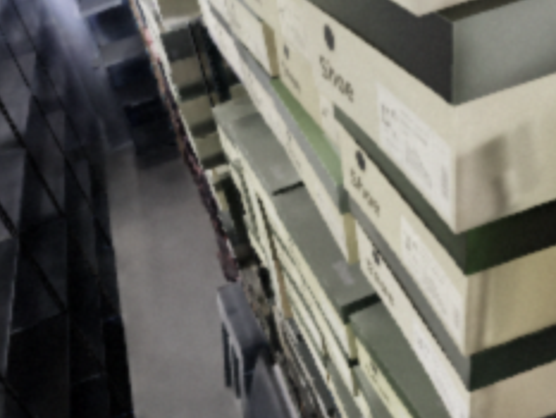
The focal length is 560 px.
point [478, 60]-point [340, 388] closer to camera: Point [478, 60]
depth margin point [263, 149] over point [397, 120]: 70 cm
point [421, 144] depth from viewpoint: 31 cm
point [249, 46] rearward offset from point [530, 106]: 59 cm
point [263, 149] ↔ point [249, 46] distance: 23 cm
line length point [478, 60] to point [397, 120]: 10 cm
